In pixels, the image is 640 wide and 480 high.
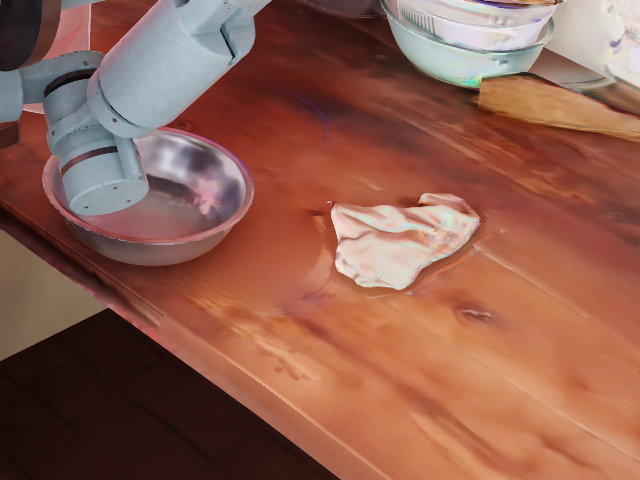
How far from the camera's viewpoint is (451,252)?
159.7 centimetres

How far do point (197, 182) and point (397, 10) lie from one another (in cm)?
58.1

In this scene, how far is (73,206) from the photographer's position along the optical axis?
1.270m

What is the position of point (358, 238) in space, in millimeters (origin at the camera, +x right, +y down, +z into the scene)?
(43, -2, 1564)

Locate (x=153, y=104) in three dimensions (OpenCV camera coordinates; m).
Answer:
(-0.141, -0.115, 1.194)

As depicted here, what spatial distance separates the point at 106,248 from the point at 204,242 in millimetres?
103

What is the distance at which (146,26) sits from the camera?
1.162m

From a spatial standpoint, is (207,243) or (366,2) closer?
(207,243)

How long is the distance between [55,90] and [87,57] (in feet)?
0.138

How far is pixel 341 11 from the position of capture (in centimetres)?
211.8

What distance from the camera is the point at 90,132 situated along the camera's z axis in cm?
126.2

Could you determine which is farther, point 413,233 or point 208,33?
point 413,233

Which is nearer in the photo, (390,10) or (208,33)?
(208,33)

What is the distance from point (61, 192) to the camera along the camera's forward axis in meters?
1.554

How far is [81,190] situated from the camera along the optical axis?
125.0 centimetres

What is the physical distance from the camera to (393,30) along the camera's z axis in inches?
78.55

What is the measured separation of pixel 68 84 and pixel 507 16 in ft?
2.623
